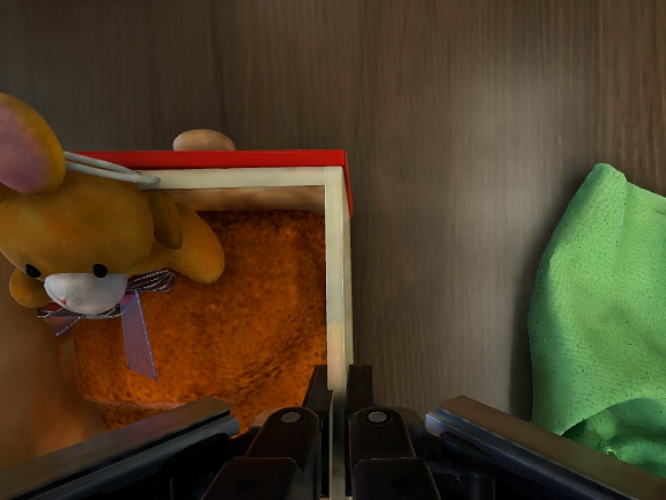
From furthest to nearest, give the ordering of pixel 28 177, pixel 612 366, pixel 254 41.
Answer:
pixel 254 41 > pixel 612 366 > pixel 28 177

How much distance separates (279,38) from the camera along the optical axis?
206 mm

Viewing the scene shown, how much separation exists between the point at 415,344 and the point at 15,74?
0.248 m

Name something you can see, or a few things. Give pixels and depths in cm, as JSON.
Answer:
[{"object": "plush toy", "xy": [69, 241], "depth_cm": 10.0}]

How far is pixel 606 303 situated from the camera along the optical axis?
0.187 m

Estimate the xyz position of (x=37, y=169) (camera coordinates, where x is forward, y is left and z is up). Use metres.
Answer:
(0.085, 0.060, 0.016)

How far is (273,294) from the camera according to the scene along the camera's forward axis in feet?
0.472

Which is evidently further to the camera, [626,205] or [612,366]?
[626,205]

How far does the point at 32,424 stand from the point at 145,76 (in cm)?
16.3

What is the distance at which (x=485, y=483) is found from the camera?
2.95 inches

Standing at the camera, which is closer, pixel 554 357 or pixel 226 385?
pixel 226 385

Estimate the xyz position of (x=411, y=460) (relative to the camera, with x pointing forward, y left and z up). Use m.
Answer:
(0.063, -0.013, -0.033)

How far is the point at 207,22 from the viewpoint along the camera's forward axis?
0.686 ft

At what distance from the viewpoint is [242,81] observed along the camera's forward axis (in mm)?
208

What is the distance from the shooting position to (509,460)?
0.068 m

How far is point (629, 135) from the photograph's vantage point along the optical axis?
192 millimetres

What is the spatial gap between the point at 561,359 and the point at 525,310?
3.2 centimetres

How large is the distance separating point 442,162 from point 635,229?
0.330 feet
